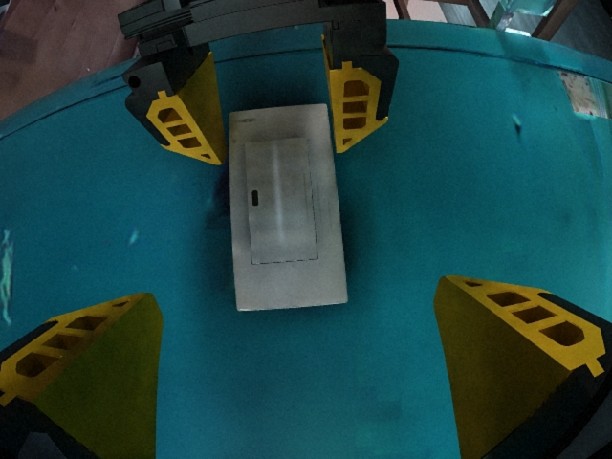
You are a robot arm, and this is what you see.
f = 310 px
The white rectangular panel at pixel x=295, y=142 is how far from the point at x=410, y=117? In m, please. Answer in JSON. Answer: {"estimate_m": 0.087}
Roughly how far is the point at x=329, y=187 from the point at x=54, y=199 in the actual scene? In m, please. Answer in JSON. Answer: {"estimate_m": 0.250}
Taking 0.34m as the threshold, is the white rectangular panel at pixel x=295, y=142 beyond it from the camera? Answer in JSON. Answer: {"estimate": false}
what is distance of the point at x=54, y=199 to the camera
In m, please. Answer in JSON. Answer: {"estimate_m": 0.216}
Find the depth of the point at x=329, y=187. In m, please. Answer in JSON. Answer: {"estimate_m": 0.165}
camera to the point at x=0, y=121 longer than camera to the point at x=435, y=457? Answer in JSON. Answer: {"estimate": true}
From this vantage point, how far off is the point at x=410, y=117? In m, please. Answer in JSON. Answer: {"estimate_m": 0.191}
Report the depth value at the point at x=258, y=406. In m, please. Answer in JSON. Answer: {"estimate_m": 0.173}
